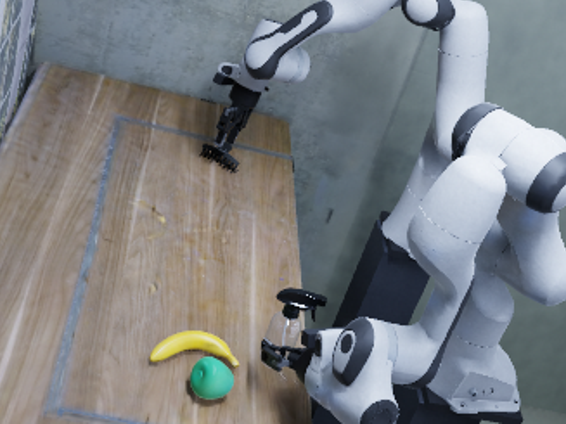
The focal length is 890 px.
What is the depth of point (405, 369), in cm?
145.3
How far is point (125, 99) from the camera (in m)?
2.48
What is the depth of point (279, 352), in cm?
163.1
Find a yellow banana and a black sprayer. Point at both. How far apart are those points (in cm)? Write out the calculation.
Yellow banana: at (161, 353), depth ≈ 164.5 cm
Black sprayer: at (302, 301), depth ≈ 166.3 cm
Gap in the image plane ≈ 27.6 cm
Depth gap = 166.3 - 164.5 = 1.8 cm
Total distance = sqrt(gap in the image plane^2 + depth gap^2) = sqrt(27.6^2 + 1.8^2) = 27.7 cm
